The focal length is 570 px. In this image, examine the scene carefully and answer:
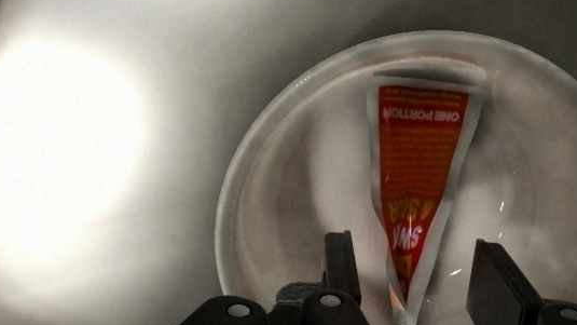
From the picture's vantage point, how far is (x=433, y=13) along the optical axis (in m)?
0.193

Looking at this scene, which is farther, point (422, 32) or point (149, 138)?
point (149, 138)

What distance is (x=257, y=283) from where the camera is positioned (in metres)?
0.177

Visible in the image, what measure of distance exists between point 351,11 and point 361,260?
3.51 inches

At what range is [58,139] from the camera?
20.7 centimetres

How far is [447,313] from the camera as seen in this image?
20.6 cm

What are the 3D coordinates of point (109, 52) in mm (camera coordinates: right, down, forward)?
(-61, -38, 198)

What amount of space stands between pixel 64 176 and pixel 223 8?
0.085m

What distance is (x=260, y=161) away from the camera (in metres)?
0.165

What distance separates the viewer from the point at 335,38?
0.196 meters

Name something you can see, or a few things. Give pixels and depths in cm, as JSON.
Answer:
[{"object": "red orange sauce packet", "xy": [410, 139], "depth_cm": 19.1}]

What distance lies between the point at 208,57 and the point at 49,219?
8.6 centimetres

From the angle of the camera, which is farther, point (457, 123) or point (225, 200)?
point (457, 123)

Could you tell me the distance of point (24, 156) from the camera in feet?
0.687

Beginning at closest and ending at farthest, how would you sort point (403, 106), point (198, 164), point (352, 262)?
point (352, 262) → point (403, 106) → point (198, 164)

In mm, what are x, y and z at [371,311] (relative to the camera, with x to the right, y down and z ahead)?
(30, 55, 210)

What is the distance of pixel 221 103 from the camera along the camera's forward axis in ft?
0.665
